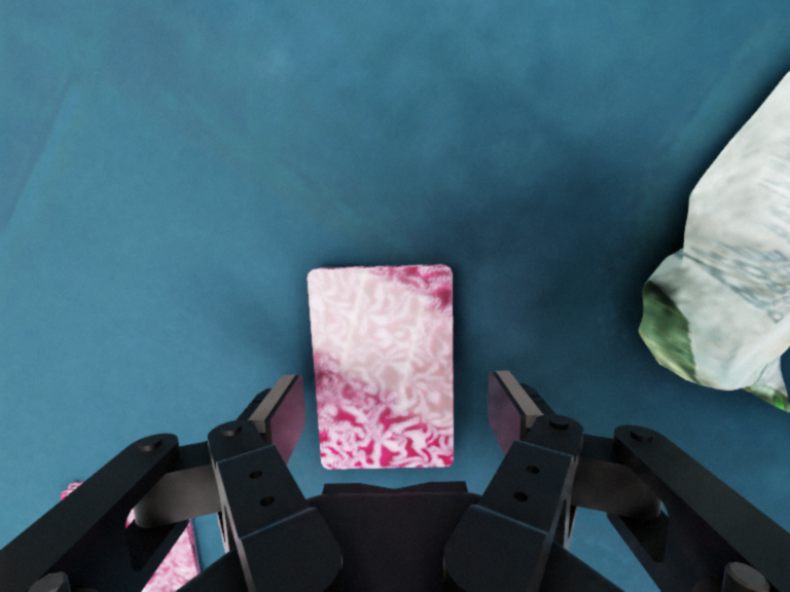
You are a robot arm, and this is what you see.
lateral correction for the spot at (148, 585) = left
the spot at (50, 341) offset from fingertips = left 154 mm, then up 14 mm, then forward 22 mm
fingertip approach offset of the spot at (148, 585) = 16 mm
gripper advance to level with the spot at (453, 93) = 21 mm
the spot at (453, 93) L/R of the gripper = right
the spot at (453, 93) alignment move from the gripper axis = right 22 mm, then up 116 mm
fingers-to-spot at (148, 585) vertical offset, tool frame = down 109 mm
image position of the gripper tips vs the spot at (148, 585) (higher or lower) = higher
